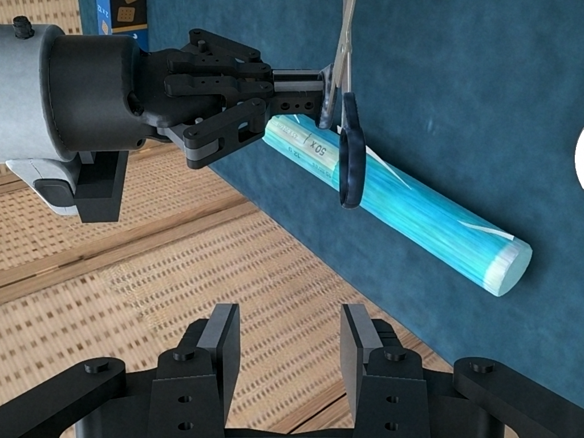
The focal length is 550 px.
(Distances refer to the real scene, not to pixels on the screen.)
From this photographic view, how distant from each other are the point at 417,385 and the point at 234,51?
12.89 inches

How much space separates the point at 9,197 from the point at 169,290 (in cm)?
59.6

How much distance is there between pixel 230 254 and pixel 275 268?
0.112 metres

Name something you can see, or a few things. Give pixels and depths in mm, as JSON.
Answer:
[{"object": "scissors", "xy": [357, 146], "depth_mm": 293}]

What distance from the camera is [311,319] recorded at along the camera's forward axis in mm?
1260

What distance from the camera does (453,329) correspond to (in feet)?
1.744

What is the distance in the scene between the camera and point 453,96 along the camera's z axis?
44.8 centimetres

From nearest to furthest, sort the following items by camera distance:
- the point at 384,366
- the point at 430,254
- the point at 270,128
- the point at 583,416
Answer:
the point at 583,416 < the point at 384,366 < the point at 430,254 < the point at 270,128

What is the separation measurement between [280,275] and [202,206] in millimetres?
256

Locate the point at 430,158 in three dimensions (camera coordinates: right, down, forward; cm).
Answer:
(12.2, -5.3, 48.7)

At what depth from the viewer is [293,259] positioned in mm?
1351

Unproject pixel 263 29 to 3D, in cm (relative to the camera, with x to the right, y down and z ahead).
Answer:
(-3.2, -20.9, 61.0)

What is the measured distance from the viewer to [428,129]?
18.83 inches

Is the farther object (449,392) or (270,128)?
(270,128)

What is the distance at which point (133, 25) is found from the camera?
2.634 ft

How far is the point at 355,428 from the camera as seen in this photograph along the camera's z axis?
89mm

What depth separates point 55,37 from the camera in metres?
0.349

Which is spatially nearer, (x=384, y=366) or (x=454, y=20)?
(x=384, y=366)
